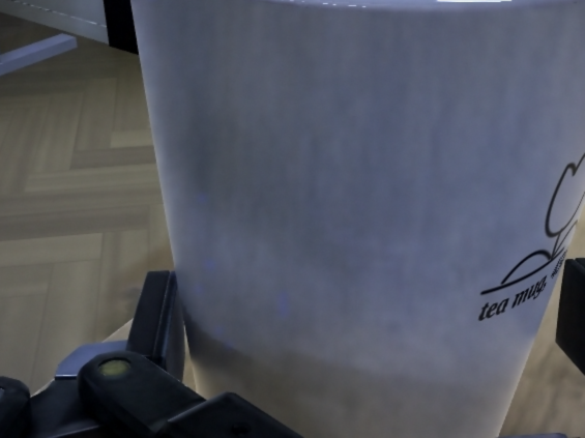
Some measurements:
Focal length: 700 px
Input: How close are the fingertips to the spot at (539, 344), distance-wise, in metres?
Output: 0.077m
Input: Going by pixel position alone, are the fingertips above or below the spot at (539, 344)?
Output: above
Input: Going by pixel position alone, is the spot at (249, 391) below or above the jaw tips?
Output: below
